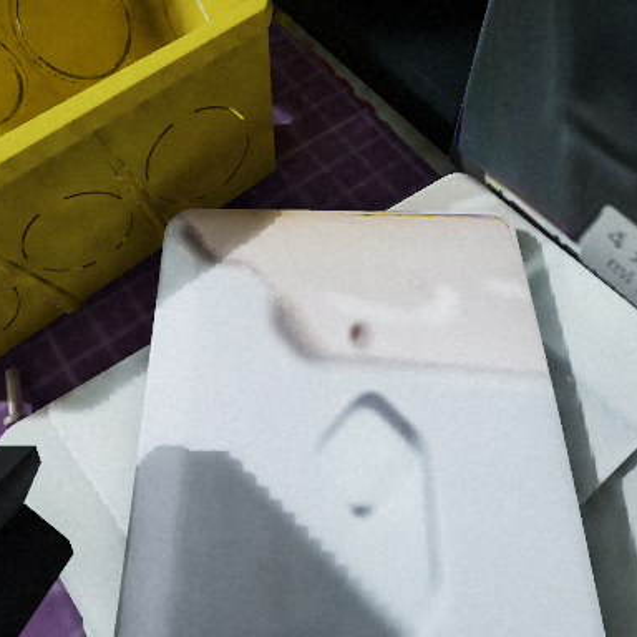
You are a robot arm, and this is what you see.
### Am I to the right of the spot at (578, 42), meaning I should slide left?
no

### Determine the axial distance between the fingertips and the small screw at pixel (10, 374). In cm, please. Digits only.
1.9

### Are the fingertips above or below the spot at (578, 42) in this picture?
below

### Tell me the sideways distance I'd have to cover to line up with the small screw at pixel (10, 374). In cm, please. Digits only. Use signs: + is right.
-7.8

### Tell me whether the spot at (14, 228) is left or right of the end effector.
left

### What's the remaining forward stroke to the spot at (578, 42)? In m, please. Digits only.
0.019

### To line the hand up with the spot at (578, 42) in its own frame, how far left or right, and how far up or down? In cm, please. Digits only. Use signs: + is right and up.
(3.3, 6.1)

